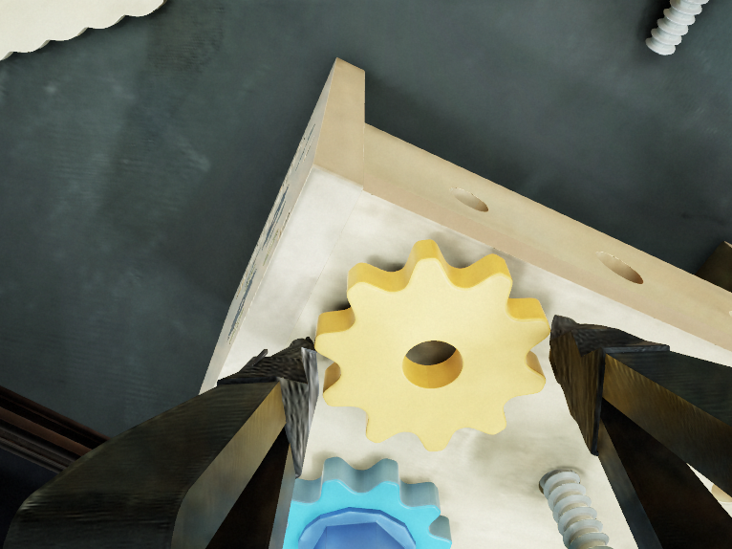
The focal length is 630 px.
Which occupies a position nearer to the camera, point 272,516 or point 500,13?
point 272,516

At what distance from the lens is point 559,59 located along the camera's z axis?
24.6cm

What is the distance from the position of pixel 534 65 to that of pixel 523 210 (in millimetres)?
81

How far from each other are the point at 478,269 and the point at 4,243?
0.24m

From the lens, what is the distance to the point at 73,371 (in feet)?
1.05

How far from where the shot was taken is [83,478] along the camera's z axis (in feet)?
0.26

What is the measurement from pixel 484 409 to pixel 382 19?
159 millimetres

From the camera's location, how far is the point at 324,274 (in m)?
0.15

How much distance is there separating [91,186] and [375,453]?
0.18 m

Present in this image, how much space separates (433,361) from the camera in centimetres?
15.9

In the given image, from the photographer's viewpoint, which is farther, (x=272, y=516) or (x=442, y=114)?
(x=442, y=114)

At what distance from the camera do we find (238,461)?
9.1 cm

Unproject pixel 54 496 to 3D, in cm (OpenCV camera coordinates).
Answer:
(-3.7, 2.6, 7.4)

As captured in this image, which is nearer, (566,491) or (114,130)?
(566,491)

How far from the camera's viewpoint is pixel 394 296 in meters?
0.13

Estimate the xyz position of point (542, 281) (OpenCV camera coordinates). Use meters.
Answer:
(0.042, 0.002, 0.147)

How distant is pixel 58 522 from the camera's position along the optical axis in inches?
2.78

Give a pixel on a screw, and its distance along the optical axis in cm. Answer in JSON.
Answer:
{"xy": [658, 44], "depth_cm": 23.4}
